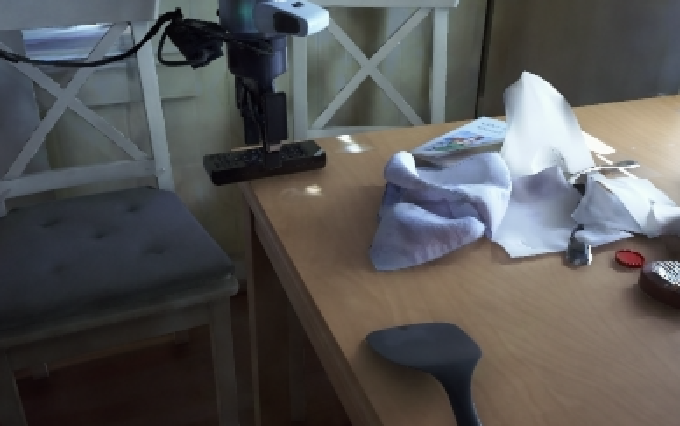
Question: Tell me how far into the scene the crumpled white paper near (535, 148) sits, measured from the camera. I need it in cm. No need to be exact. Number only.
Answer: 91

Question: The black remote near (298, 158): less than 42 centimetres from camera?
Answer: No.

Question: Using depth, how far is point (405, 318) from the cloth towel near (481, 197), in cm? No need to be exact. Number only.
Answer: 19

Question: How much more remote from the camera is the cloth towel near (481, 197) than the spatula near (453, 349), in cm? No need to be exact. Number only.
Answer: 19

Question: How far is the spatula near (453, 349) located from the crumpled white paper near (535, 148), in cm? No need to be exact. Number only.
Answer: 44

